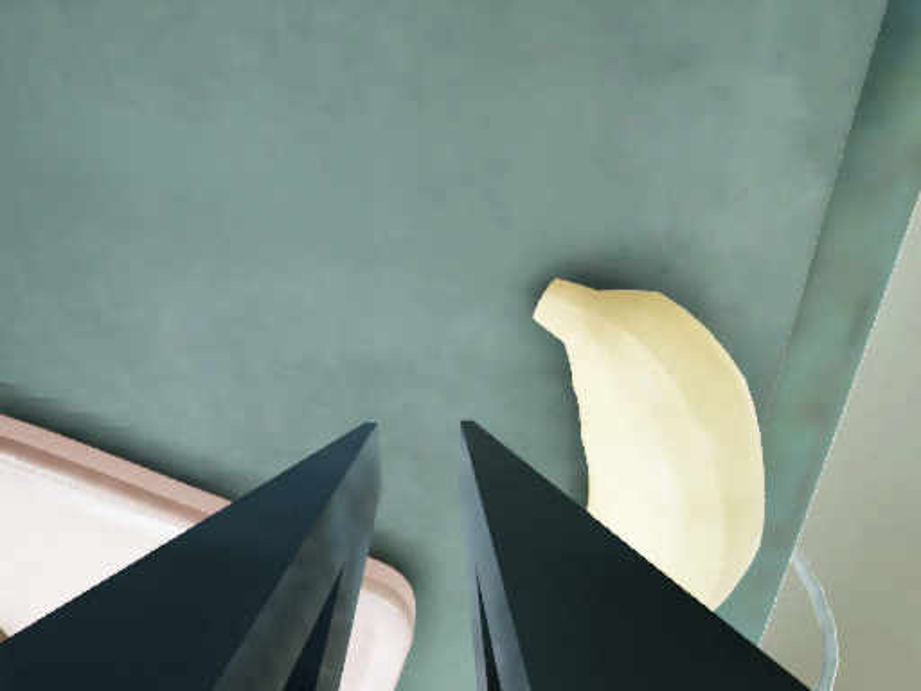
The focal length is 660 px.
The yellow banana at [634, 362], left of the hand or right of it?
Answer:
right
From the hand camera, give pixel [0, 582]'s vertical offset from the gripper centerline. A rough figure will do.
Answer:
down: 0.08 m
How far ahead along the tool axis is pixel [727, 412] from the TCP? A rough figure will do.
Answer:
approximately 0.04 m
